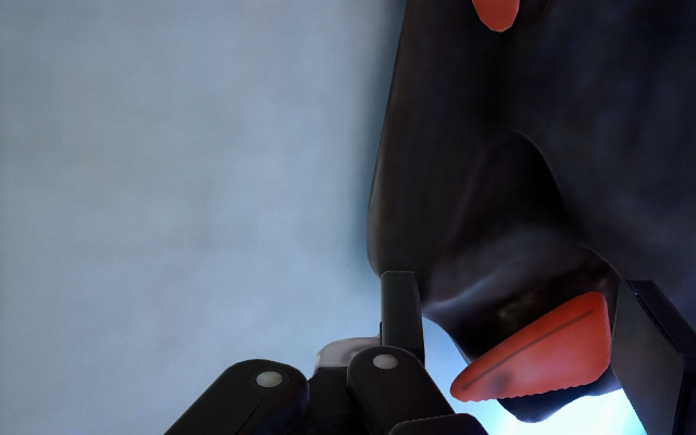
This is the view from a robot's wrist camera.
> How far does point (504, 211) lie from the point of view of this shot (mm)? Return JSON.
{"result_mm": 226}
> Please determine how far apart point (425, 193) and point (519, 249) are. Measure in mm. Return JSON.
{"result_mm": 34}
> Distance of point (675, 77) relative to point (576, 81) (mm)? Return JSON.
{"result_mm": 24}
